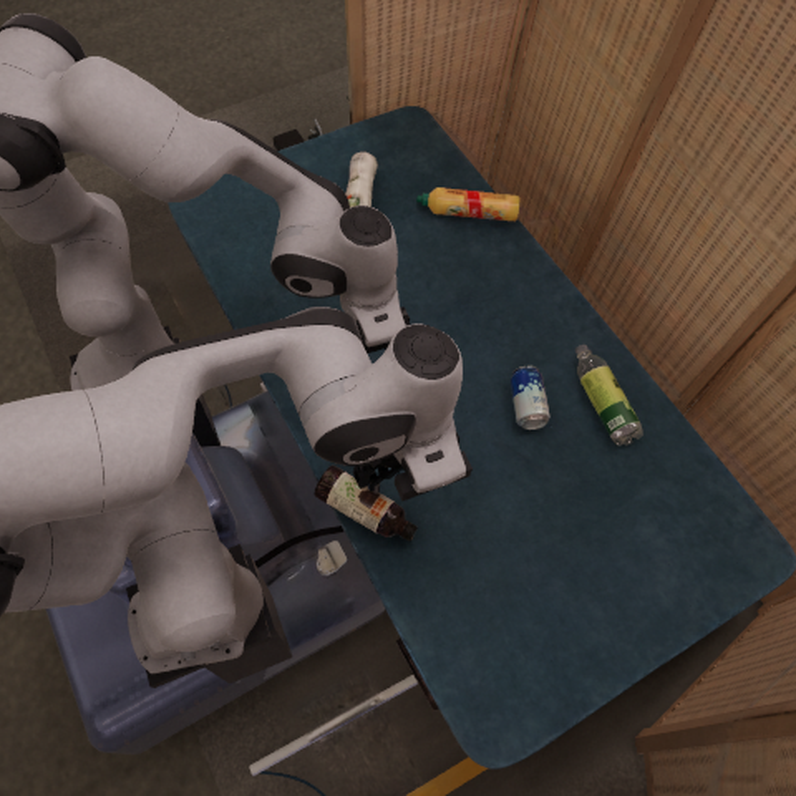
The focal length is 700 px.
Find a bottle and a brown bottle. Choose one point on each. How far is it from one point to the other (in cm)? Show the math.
Bottle: at (602, 390), depth ≈ 136.9 cm
Brown bottle: at (362, 499), depth ≈ 124.2 cm
Difference across the image ≈ 50.8 cm
Depth difference = 136.9 − 124.2 = 12.7 cm
Total distance = √(difference across the image² + depth difference²) = √(50.8² + 12.7²) = 52.4 cm
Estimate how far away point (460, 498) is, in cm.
131.5
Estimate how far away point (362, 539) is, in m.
1.272
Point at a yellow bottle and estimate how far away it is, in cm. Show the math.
Position in the image: (451, 206)
Edge pixels: (428, 199), (518, 208)
Size in the image = √((518 − 428)² + (208 − 199)²) = 90 px
Physical size ≈ 20.9 cm
Depth = focal length × physical size / size in the image = 700 × 20.9 / 90 = 162.6 cm
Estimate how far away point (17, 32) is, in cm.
78.8
